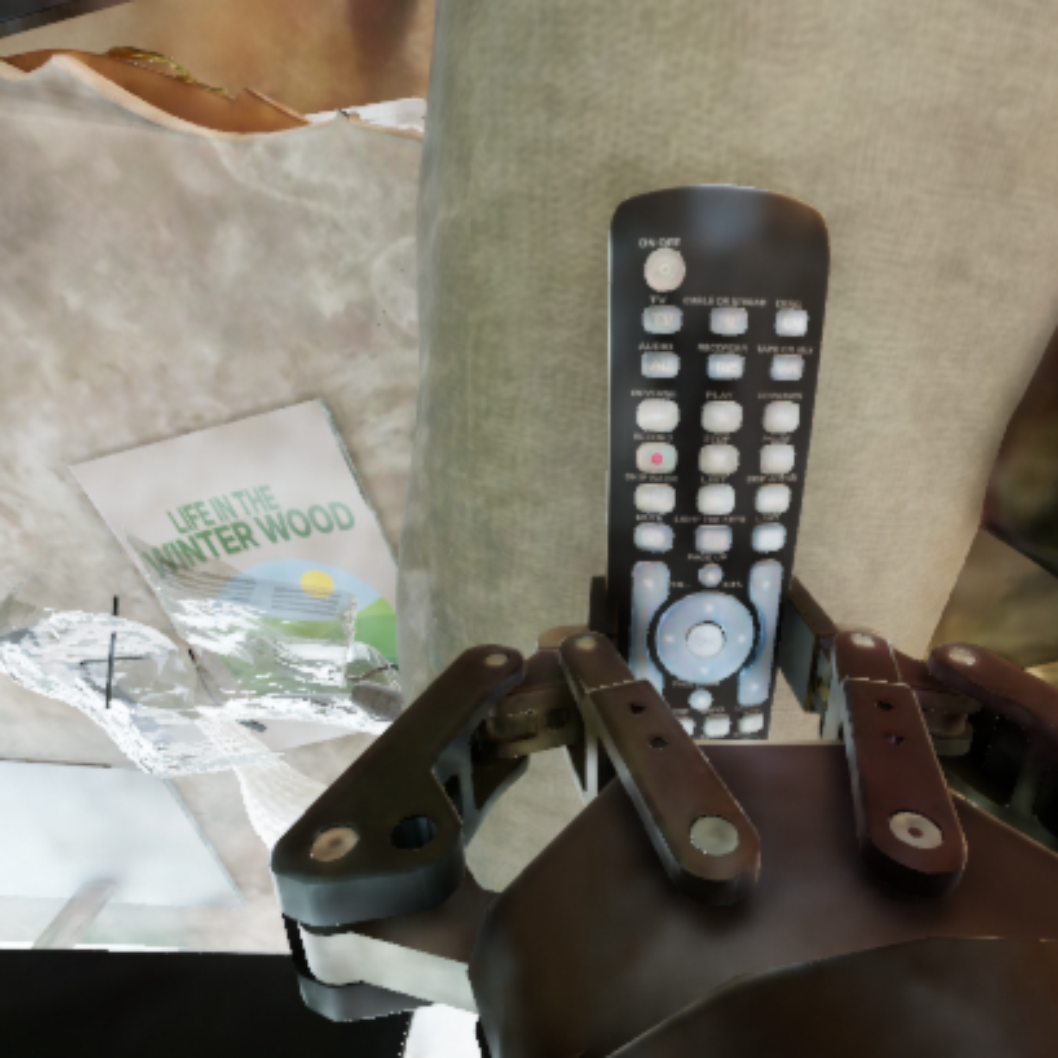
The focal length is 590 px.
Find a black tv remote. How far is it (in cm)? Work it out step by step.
Pixel: (702, 544)
Edge pixels: (608, 457), (806, 465)
Size in pixels = √((806 − 608)² + (465 − 457)²) = 198 px
True size ≈ 4.8 cm
Depth = focal length × true size / size in pixels = 590 × 4.8 / 198 = 14.3 cm
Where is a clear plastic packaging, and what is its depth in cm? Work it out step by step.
Pixel: (159, 694)
Edge pixels: (5, 597), (248, 762)
Size in pixels = √((248 − 5)² + (762 − 597)²) = 294 px
True size ≈ 16.9 cm
Depth = focal length × true size / size in pixels = 590 × 16.9 / 294 = 33.9 cm
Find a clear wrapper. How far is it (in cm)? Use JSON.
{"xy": [272, 619], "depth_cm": 32.5}
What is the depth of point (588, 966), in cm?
6.4
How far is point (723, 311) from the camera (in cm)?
12.7
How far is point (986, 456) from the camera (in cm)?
23.1
